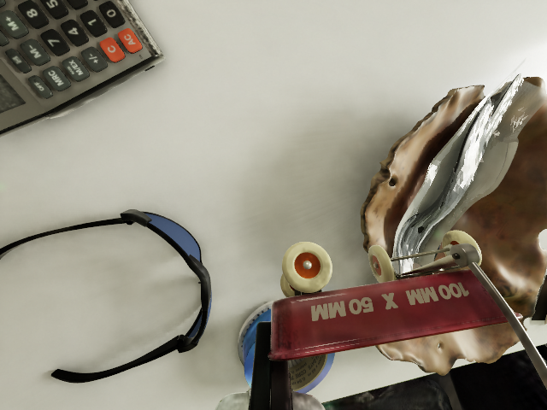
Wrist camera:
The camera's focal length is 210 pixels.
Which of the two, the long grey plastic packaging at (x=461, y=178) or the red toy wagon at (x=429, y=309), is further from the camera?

the long grey plastic packaging

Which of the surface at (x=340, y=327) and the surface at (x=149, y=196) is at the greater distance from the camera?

the surface at (x=149, y=196)

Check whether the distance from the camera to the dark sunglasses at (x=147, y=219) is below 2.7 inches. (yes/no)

no

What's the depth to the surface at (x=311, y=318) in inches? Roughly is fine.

3 inches

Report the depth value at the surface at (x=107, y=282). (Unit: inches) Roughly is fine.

8 inches

